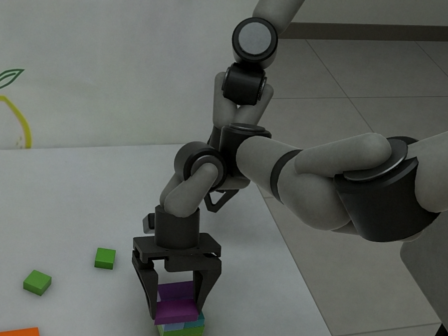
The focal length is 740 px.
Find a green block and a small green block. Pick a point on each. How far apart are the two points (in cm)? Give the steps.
Green block: pixel (193, 331), depth ≈ 101.4 cm
Small green block: pixel (36, 279), depth ≈ 104.7 cm
Difference across the image ≈ 23.4 cm
Depth difference = 104.7 - 101.4 = 3.3 cm
Distance = sqrt(difference across the image^2 + depth difference^2) = sqrt(23.4^2 + 3.3^2) = 23.6 cm
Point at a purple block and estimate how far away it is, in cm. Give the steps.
Location: (169, 314)
Edges: (174, 300), (176, 323)
Apparent span = sqrt((176 - 174)^2 + (323 - 300)^2) = 23 px
Actual span ≈ 3.0 cm
Distance from the camera = focal length * actual span / apparent span = 740 * 3.0 / 23 = 96.5 cm
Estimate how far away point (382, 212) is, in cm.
65.3
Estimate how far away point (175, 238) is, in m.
0.910
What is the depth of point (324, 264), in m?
2.295
